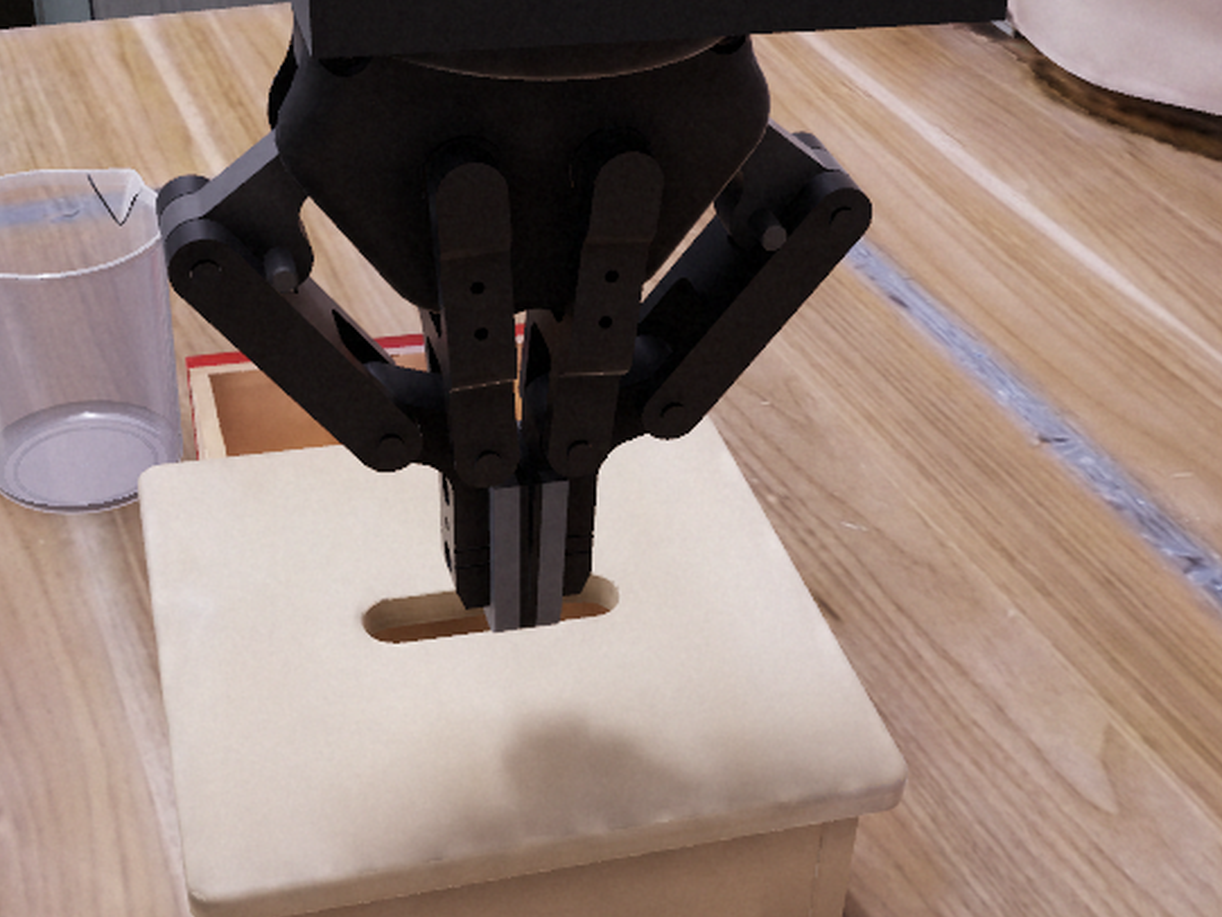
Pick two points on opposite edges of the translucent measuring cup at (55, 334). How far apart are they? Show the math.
Real size ~ 11.6 cm
Opposite edges: (34, 172), (79, 512)
Size in pixels = sqrt((79 - 34)**2 + (512 - 172)**2) = 343 px
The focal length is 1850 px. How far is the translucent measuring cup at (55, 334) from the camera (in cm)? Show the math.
Distance from the camera = focal length * real size / size in pixels = 1850 * 11.6 / 343 = 62.6 cm
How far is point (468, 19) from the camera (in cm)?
22.0
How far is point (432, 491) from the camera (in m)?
0.46
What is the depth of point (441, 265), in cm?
30.7
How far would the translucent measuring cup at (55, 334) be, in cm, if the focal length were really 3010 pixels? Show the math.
Distance from the camera = focal length * real size / size in pixels = 3010 * 11.6 / 343 = 101.8 cm
